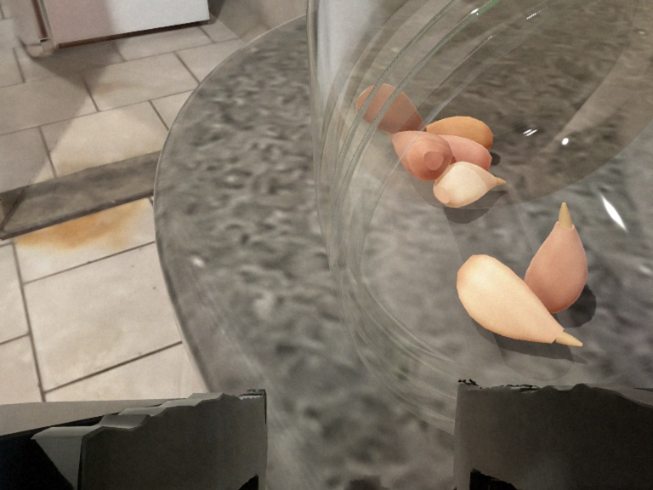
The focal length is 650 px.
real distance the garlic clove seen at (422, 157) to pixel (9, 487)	16.2 cm.
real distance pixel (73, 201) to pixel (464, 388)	156.9 cm.
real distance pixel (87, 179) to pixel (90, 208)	12.1 cm.
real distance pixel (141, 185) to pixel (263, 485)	155.7 cm.
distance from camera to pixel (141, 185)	157.1 cm.
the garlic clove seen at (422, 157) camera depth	18.1 cm.
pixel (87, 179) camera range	159.8 cm.
